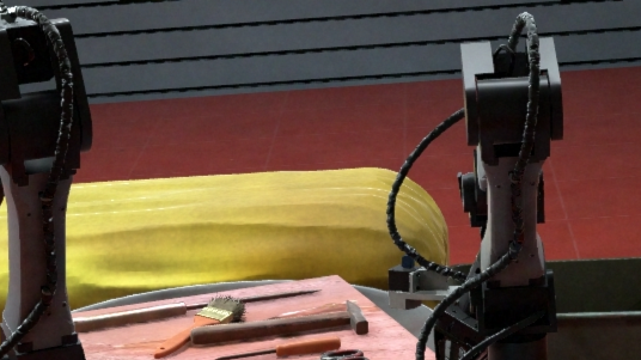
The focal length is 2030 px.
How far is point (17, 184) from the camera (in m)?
1.869
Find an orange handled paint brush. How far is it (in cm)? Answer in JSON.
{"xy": [233, 311], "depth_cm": 250.9}
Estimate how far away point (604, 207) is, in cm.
378.7
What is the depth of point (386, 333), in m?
2.424
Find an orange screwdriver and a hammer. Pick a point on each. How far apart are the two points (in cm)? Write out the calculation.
Orange screwdriver: pixel (284, 348), depth ≈ 236.2 cm
Hammer: pixel (233, 334), depth ≈ 243.3 cm
Difference across the image ≈ 6.1 cm
Depth difference = 243.3 − 236.2 = 7.1 cm
Total distance = √(difference across the image² + depth difference²) = √(6.1² + 7.1²) = 9.4 cm
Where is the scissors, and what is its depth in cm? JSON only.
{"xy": [345, 358], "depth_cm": 231.2}
